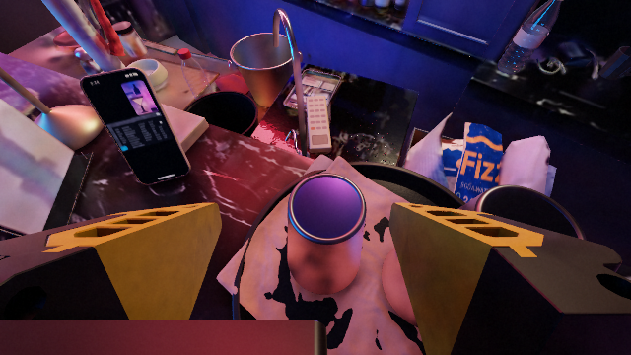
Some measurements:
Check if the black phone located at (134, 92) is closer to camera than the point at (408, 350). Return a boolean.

False

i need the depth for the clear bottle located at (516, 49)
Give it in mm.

840 mm.

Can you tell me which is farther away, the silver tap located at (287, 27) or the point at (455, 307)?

The silver tap located at (287, 27).

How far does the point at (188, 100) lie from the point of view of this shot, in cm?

82.4 cm.

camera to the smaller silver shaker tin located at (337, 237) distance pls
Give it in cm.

17.0 cm.

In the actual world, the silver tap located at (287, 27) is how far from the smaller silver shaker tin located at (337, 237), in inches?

9.7 in.

